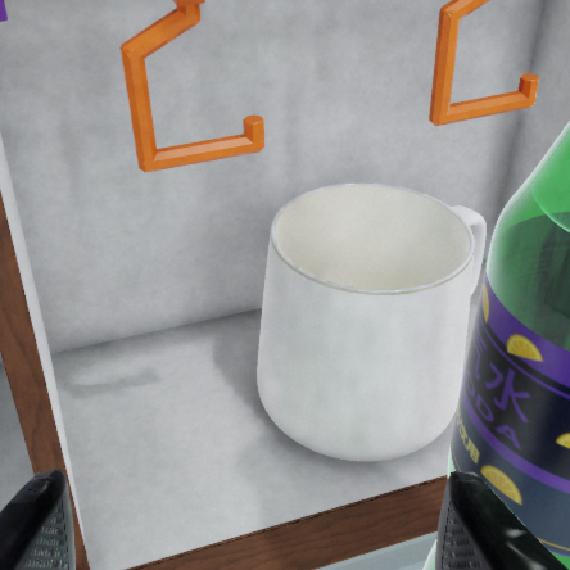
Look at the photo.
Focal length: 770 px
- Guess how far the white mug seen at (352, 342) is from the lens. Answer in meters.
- Depth: 0.294 m.
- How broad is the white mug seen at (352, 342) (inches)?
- My estimate is 3.3 in.
